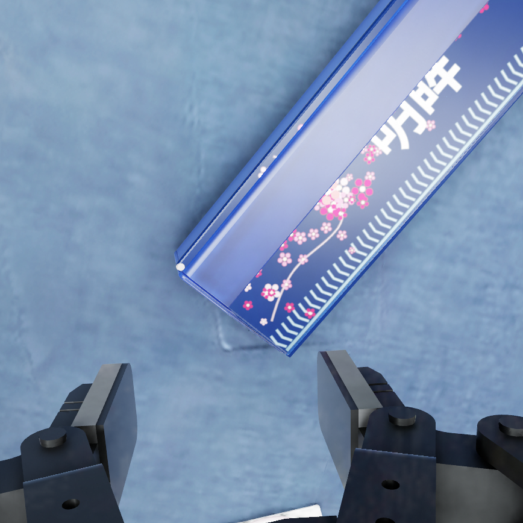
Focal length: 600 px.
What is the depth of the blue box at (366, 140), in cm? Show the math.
Real span ≈ 5.9 cm
Endpoints: (305, 91), (433, 195)
Span in pixels = √((433 − 305)² + (195 − 91)²) = 165 px
Distance = focal length × real span / span in pixels = 600 × 5.9 / 165 = 21.5 cm
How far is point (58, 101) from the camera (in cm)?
22.1
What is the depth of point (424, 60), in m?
0.198
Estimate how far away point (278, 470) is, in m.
0.280
